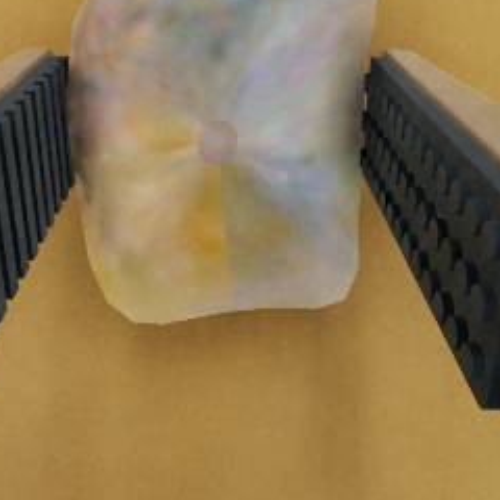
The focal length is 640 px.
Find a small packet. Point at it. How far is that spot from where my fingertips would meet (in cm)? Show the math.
Where the fingertips would meet: at (218, 112), depth: about 10.2 cm
Small packet: at (205, 186), depth: about 9.5 cm
Forward = object depth - fingertip depth = 9.5 - 10.2 = -0.7 cm
Right of the fingertips: about -0.2 cm
Down from the fingertips: about 1.2 cm
Distance = sqrt(forward^2 + right^2 + down^2) = sqrt((-0.7)^2 + (-0.2)^2 + 1.2^2) = 1.4 cm
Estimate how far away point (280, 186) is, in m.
0.096
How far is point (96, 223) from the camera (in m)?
0.098
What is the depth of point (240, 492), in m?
0.135
